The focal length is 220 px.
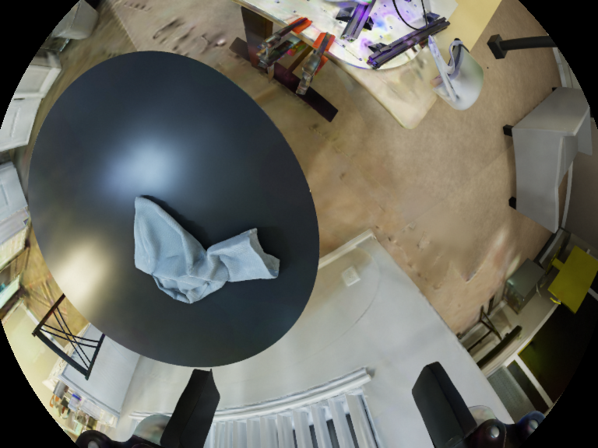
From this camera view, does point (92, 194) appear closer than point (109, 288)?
Yes

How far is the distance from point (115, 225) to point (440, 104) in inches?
69.15

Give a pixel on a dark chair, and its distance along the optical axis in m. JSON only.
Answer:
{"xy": [101, 339], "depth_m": 0.804}

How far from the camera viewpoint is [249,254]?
42.1cm

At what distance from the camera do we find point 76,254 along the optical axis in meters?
0.426

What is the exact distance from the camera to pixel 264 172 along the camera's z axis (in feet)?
1.392

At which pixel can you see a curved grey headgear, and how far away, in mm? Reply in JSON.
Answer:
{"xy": [459, 87], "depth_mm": 295}

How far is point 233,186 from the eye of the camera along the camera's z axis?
427mm

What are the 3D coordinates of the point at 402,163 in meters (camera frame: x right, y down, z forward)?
(0.654, -0.380, 1.217)

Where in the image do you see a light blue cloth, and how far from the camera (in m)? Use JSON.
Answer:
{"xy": [170, 250], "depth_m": 0.446}

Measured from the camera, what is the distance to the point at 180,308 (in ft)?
1.779

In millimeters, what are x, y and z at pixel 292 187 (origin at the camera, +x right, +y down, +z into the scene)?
(-14, -77, 444)

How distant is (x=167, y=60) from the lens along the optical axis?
0.295 metres

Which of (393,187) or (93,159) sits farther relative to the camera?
(393,187)

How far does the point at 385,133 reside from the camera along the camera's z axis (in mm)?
1129

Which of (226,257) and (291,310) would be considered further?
(291,310)

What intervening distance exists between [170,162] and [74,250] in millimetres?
502

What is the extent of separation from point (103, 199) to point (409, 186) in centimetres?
153.1

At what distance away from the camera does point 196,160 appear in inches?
15.53

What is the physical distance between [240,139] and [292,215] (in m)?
0.194
